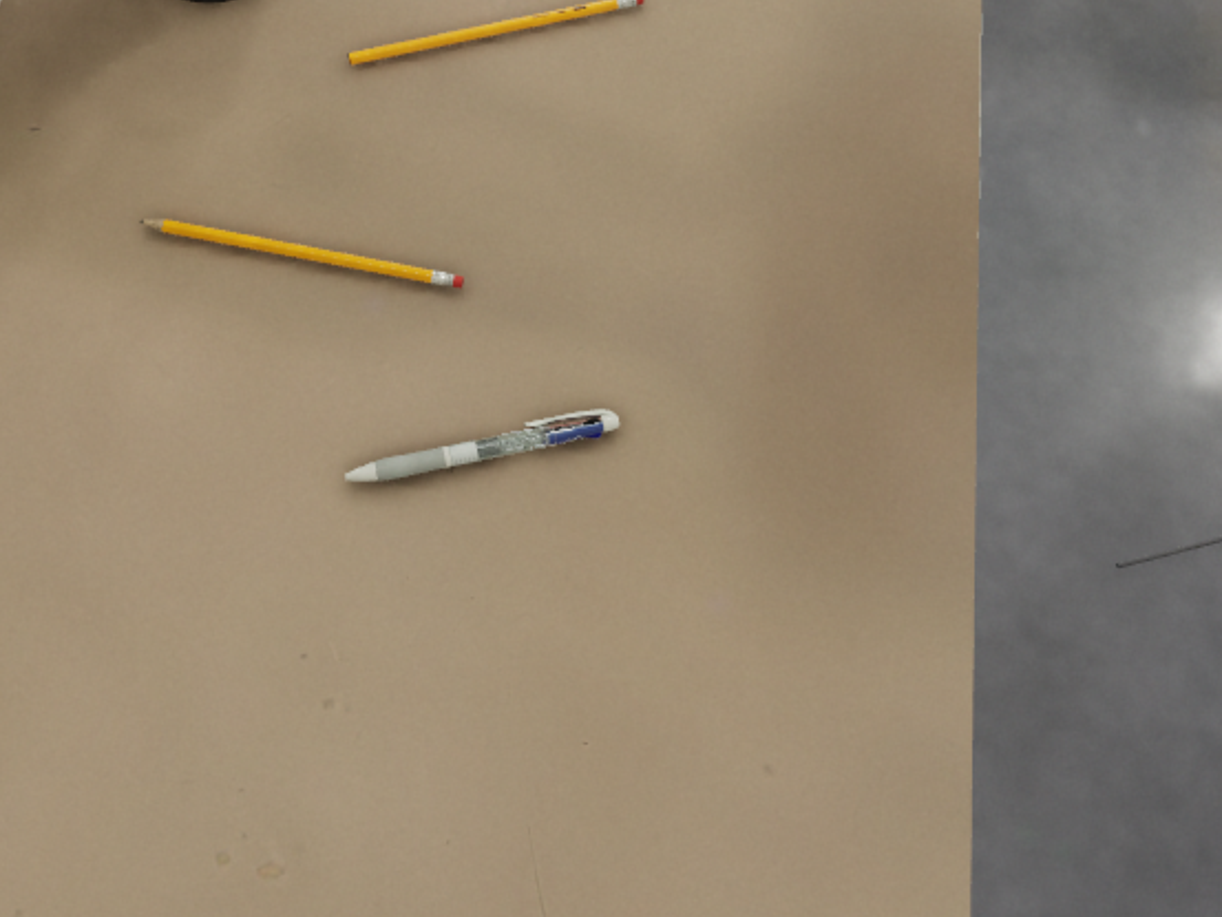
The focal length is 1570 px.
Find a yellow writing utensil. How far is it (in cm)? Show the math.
Pixel: (418, 277)
Edge pixels: (139, 220), (463, 282)
Span in the image = sqrt((463 - 139)**2 + (282 - 220)**2) = 330 px
Physical span ~ 18.3 cm
Distance = focal length * physical span / span in the image = 1570 * 18.3 / 330 = 87.1 cm
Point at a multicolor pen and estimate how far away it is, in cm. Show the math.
Pixel: (597, 423)
Edge pixels: (344, 474), (618, 418)
Span in the image = sqrt((618 - 344)**2 + (474 - 418)**2) = 280 px
Physical span ~ 14.3 cm
Distance = focal length * physical span / span in the image = 1570 * 14.3 / 280 = 80.2 cm
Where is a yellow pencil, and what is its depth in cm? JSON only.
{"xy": [597, 5], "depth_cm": 96.6}
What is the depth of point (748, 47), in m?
0.964
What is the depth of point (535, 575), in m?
0.779
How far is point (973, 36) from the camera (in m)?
0.977
